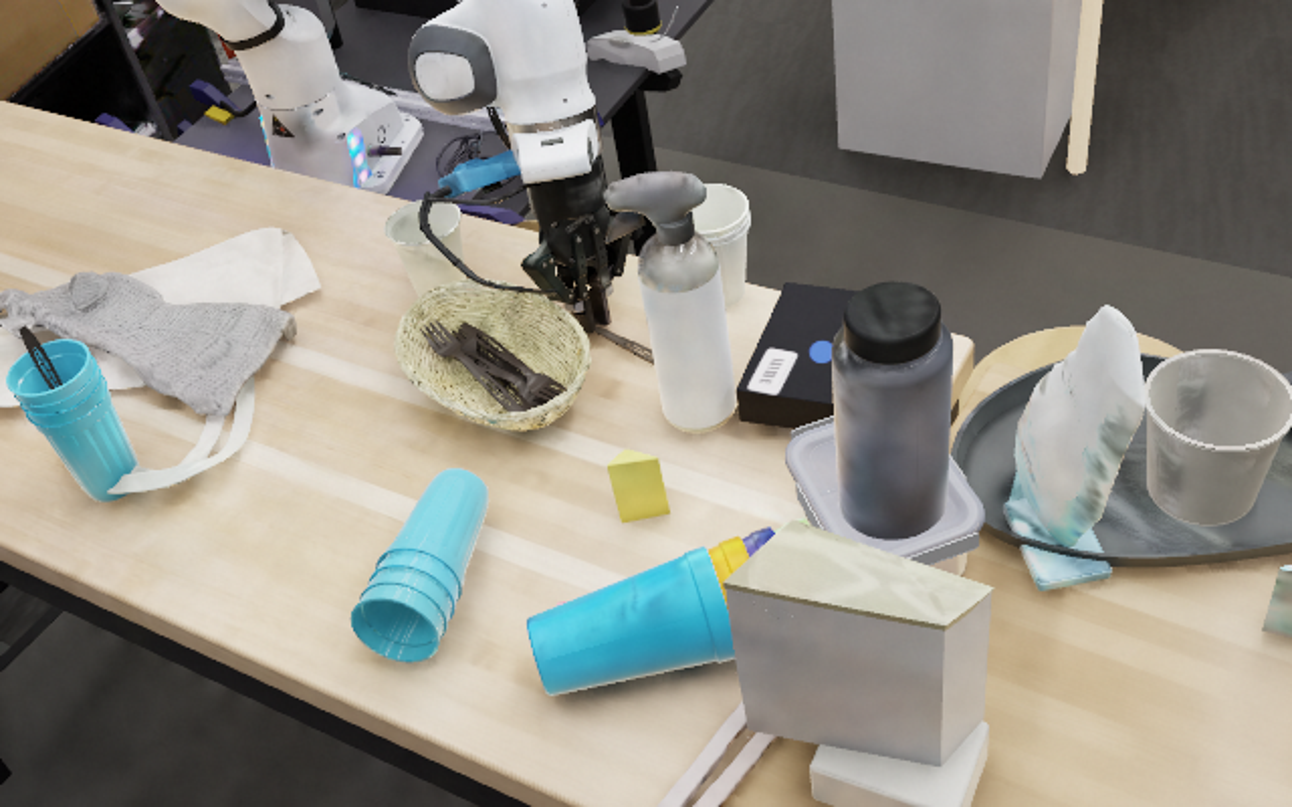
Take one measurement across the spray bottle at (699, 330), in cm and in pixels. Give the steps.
True size ≈ 7.0 cm
Edge pixels: (650, 337), (728, 327)
Size in pixels = sqrt((728 - 650)^2 + (337 - 327)^2) = 79 px
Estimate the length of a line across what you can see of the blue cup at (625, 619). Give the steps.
True size ≈ 7.5 cm
Edge pixels: (614, 583), (644, 675)
Size in pixels = sqrt((644 - 614)^2 + (675 - 583)^2) = 97 px
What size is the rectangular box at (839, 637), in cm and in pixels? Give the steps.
True size ≈ 17.9 cm
Edge pixels: (729, 617), (987, 666)
Size in pixels = sqrt((987 - 729)^2 + (666 - 617)^2) = 263 px
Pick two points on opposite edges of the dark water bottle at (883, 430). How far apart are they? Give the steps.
True size ≈ 8.6 cm
Edge pixels: (834, 430), (950, 430)
Size in pixels = 950 - 834 = 116 px
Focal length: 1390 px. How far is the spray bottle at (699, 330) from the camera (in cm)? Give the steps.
Depth = focal length * true size / size in pixels = 1390 * 7.0 / 79 = 123.2 cm
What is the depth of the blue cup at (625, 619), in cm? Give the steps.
Depth = focal length * true size / size in pixels = 1390 * 7.5 / 97 = 107.5 cm
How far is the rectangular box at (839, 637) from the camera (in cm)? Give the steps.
Depth = focal length * true size / size in pixels = 1390 * 17.9 / 263 = 94.6 cm
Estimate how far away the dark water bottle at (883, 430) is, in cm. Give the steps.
Depth = focal length * true size / size in pixels = 1390 * 8.6 / 116 = 103.1 cm
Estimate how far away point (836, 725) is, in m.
0.97
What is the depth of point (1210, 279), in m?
2.79
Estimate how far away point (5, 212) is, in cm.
174.3
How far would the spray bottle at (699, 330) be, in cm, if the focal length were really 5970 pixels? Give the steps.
Depth = focal length * true size / size in pixels = 5970 * 7.0 / 79 = 529.0 cm
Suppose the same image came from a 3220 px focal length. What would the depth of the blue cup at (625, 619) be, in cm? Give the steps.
Depth = focal length * true size / size in pixels = 3220 * 7.5 / 97 = 249.0 cm
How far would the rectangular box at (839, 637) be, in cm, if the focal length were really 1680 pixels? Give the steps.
Depth = focal length * true size / size in pixels = 1680 * 17.9 / 263 = 114.3 cm
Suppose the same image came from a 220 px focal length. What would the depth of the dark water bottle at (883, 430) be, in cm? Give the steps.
Depth = focal length * true size / size in pixels = 220 * 8.6 / 116 = 16.3 cm
